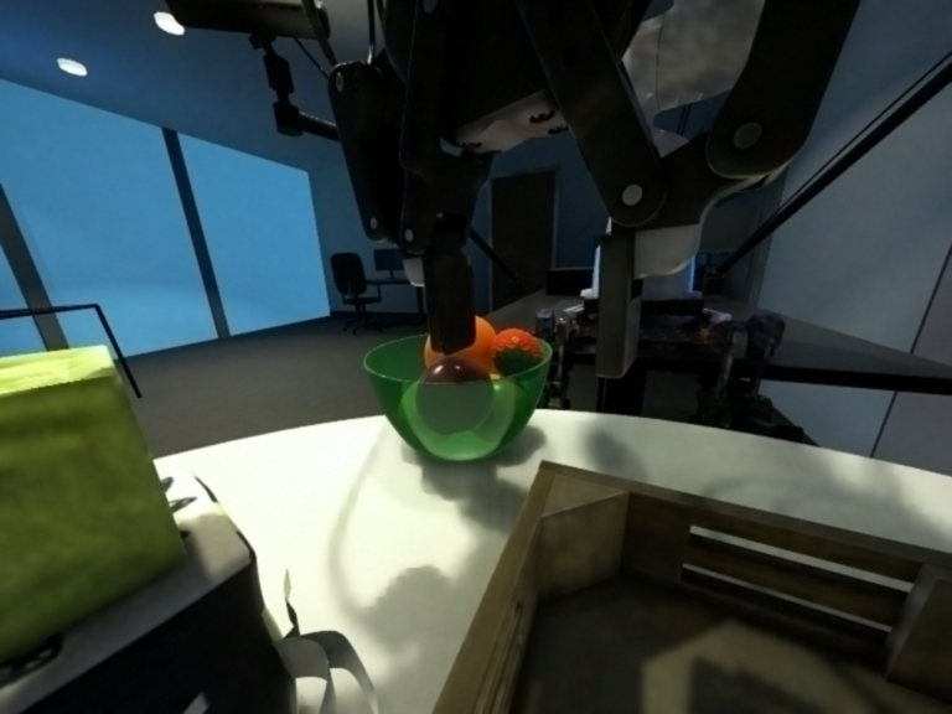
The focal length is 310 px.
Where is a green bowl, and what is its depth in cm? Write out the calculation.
Pixel: (454, 436)
Edges: (375, 395), (539, 401)
Span in the image = sqrt((539 - 375)^2 + (401 - 395)^2) = 164 px
Real span ≈ 11.5 cm
Distance = focal length * real span / span in the image = 310 * 11.5 / 164 = 21.7 cm
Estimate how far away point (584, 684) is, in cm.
11.1
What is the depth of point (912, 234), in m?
1.112
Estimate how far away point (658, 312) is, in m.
0.489
